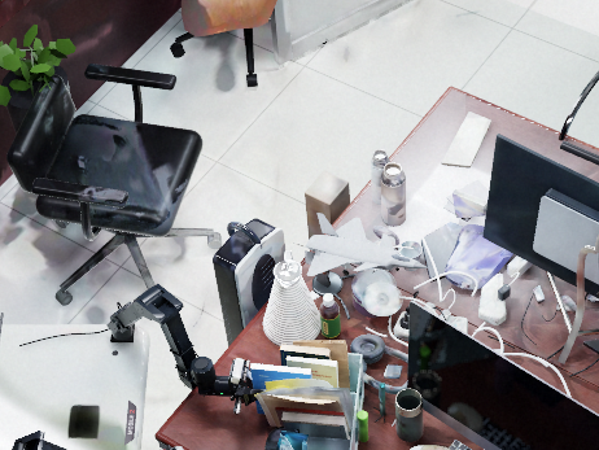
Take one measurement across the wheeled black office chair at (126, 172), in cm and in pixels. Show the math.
Real size ≈ 61.0 cm
Opposite edges: (35, 204), (202, 146)
Size in the image = √((202 − 35)² + (204 − 146)²) = 177 px
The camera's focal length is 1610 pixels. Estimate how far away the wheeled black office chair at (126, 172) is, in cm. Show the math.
Distance from the camera = focal length × real size ÷ size in the image = 1610 × 61.0 ÷ 177 = 554.9 cm
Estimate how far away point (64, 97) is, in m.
5.58
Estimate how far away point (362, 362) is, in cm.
439.4
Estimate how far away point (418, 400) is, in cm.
434.4
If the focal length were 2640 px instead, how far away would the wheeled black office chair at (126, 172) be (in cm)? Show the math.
Distance from the camera = focal length × real size ÷ size in the image = 2640 × 61.0 ÷ 177 = 909.8 cm
